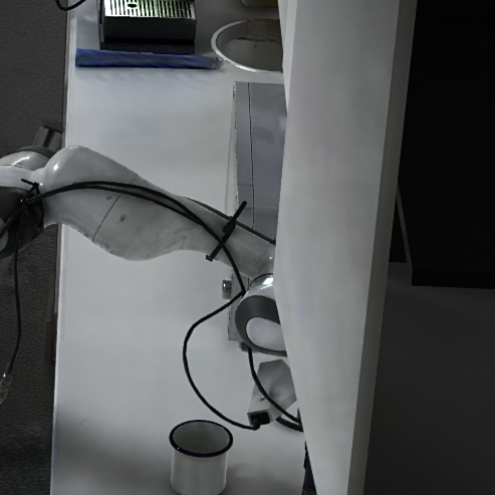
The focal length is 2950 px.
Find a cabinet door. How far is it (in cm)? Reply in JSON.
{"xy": [348, 232], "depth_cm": 298.2}
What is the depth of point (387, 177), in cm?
279.9
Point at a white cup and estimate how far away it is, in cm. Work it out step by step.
Position in the image: (192, 450)
Opposite edges: (172, 457), (226, 457)
Size in pixels = 226 - 172 = 54 px
True size ≈ 7.8 cm
Depth = focal length * true size / size in pixels = 2950 * 7.8 / 54 = 426.1 cm
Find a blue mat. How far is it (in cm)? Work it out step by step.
Position in the image: (153, 61)
Opposite edges: (75, 57), (215, 60)
Size in pixels = sqrt((215 - 75)^2 + (60 - 57)^2) = 140 px
True size ≈ 26.0 cm
Depth = focal length * true size / size in pixels = 2950 * 26.0 / 140 = 547.9 cm
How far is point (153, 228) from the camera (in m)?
3.968
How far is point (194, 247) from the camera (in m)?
4.067
